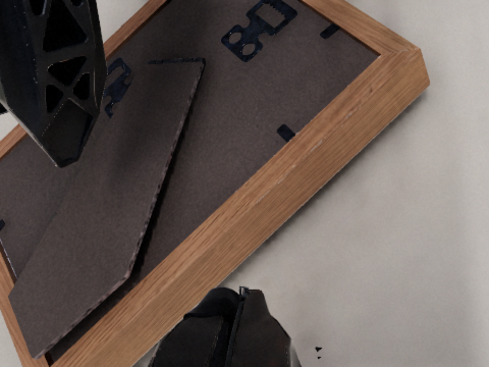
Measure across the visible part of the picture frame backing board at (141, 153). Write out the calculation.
Physical size ≈ 15.0 cm
Edge pixels: (15, 273), (301, 3)
Size in the image = √((301 - 15)² + (273 - 3)²) = 393 px
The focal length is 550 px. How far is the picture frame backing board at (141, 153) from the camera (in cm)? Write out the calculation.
Depth = focal length · physical size / size in the image = 550 · 15.0 / 393 = 21.0 cm
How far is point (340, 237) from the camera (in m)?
0.19
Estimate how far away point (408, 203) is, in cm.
18.8
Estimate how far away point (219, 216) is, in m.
0.18
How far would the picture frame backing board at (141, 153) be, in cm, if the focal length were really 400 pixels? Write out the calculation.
Depth = focal length · physical size / size in the image = 400 · 15.0 / 393 = 15.3 cm
